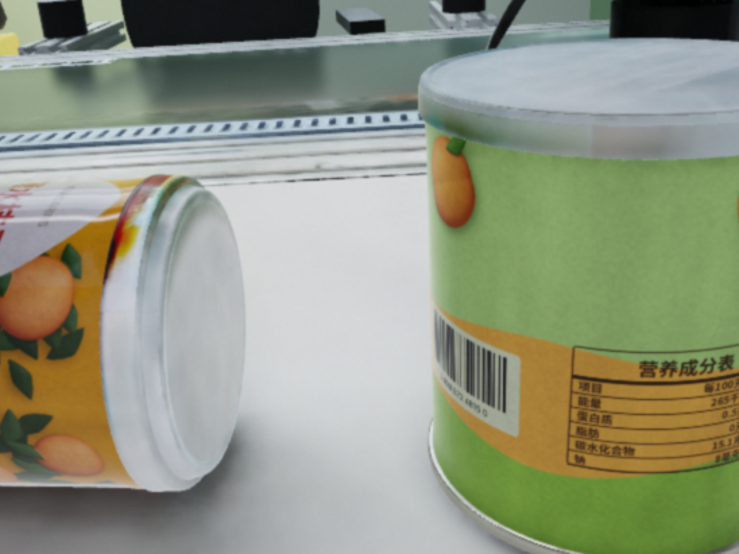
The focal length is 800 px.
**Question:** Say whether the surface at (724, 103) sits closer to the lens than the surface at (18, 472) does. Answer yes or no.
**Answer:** yes

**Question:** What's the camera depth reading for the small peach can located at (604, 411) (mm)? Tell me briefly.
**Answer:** Close to 136 millimeters.

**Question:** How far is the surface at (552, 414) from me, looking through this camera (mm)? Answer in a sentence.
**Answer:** The camera is 141 millimeters from the surface at (552, 414).

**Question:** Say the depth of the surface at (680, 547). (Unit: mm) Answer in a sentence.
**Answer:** It's about 147 millimeters away.

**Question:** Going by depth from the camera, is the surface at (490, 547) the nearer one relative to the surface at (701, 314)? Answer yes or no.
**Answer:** no

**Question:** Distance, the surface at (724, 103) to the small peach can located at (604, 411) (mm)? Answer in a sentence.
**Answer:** The distance is about 53 millimeters.

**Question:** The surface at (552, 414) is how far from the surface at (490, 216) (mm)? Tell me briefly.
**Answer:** Roughly 37 millimeters.

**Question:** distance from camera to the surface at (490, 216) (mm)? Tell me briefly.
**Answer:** Depth: 134 millimeters.

